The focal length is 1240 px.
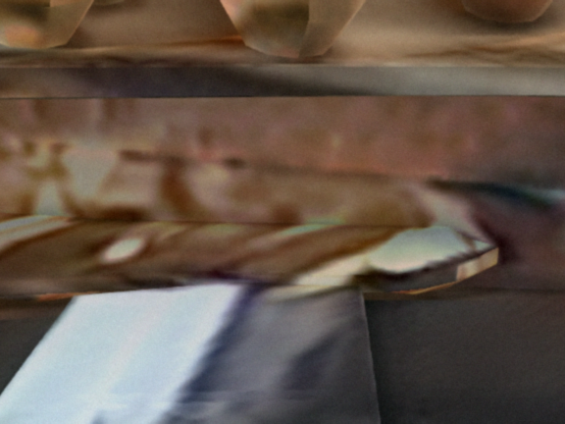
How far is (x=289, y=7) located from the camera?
0.269 meters

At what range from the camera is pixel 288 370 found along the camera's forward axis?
391 mm

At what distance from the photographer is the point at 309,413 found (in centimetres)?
36.7

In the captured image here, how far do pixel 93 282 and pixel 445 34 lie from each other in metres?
0.184

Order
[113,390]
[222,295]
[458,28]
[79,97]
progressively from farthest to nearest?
[222,295]
[113,390]
[458,28]
[79,97]

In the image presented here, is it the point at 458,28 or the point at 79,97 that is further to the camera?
the point at 458,28

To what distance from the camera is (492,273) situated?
482mm

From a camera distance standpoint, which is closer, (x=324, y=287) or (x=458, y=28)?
(x=458, y=28)

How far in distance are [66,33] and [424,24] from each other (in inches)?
3.82

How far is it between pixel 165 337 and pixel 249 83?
147mm

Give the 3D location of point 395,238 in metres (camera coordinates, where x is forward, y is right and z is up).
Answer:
(0.465, 0.043, -0.010)

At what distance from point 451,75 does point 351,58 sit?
24 millimetres

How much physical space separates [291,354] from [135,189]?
4.16 inches

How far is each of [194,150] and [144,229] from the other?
0.115 feet

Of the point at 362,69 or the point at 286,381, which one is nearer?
the point at 362,69

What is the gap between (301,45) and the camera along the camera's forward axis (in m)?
0.279

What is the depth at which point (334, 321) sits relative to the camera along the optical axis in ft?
1.392

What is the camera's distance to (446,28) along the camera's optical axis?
0.323m

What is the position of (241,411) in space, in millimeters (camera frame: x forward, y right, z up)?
(366, -12, -59)

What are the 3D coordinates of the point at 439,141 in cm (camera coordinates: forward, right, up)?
(46.2, 5.9, 2.6)

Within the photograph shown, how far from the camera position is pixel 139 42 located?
296 millimetres

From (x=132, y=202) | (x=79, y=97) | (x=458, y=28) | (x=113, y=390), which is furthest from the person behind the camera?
(x=132, y=202)

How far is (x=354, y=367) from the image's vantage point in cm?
39.4
